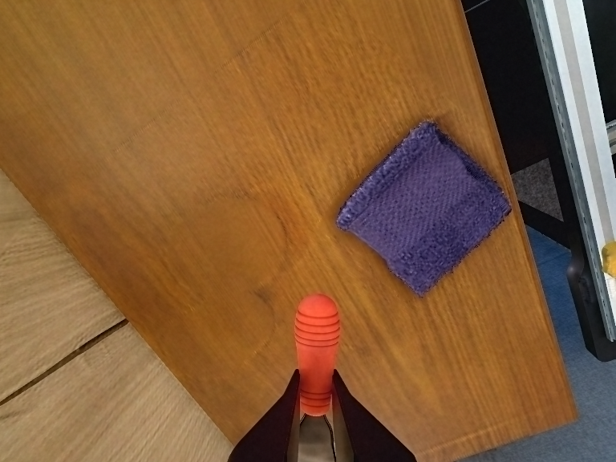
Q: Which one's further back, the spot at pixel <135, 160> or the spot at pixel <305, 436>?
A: The spot at pixel <135, 160>.
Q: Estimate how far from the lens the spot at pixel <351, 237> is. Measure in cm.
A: 28.4 centimetres.
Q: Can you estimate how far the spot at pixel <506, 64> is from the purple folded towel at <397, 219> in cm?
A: 48.9 centimetres.
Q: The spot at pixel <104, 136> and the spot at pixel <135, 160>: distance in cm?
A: 2.6 centimetres.
